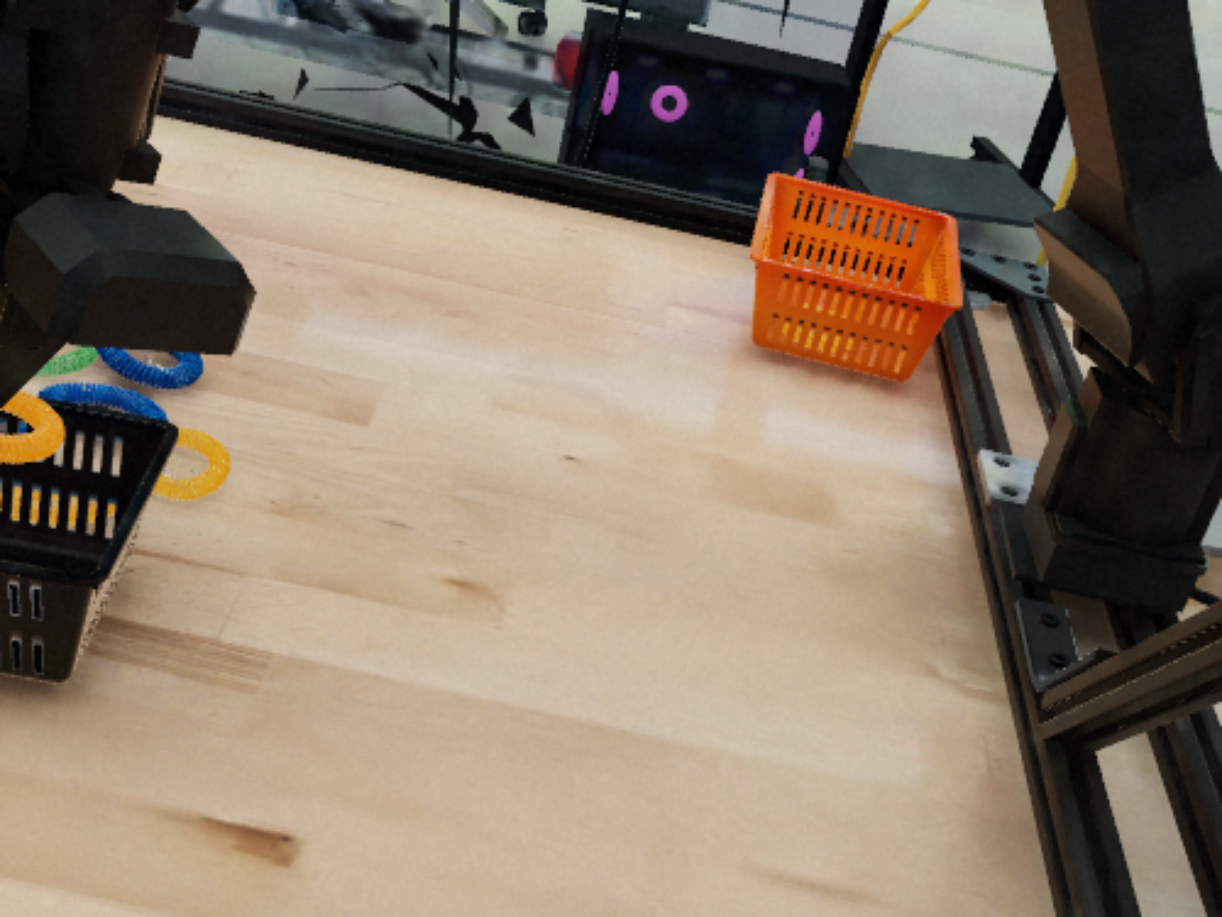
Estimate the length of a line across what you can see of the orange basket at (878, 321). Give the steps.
Real size ≈ 11.3 cm
Opposite edges: (750, 254), (962, 308)
Apparent size = √((962 − 750)² + (308 − 254)²) = 219 px
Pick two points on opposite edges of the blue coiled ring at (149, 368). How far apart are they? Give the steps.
Real size ≈ 4.2 cm
Opposite edges: (107, 366), (202, 372)
Apparent size = √((202 − 107)² + (372 − 366)²) = 95 px
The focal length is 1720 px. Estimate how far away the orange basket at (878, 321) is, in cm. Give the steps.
Distance from the camera = focal length × real size / apparent size = 1720 × 11.3 / 219 = 88.7 cm
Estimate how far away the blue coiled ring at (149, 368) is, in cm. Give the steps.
Distance from the camera = focal length × real size / apparent size = 1720 × 4.2 / 95 = 76.0 cm
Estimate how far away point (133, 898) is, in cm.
50.2
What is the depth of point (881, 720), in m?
0.655
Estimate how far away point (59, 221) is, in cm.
47.2
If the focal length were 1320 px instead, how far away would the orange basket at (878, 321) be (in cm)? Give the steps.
Distance from the camera = focal length × real size / apparent size = 1320 × 11.3 / 219 = 68.1 cm
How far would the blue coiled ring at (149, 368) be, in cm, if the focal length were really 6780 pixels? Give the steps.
Distance from the camera = focal length × real size / apparent size = 6780 × 4.2 / 95 = 299.7 cm
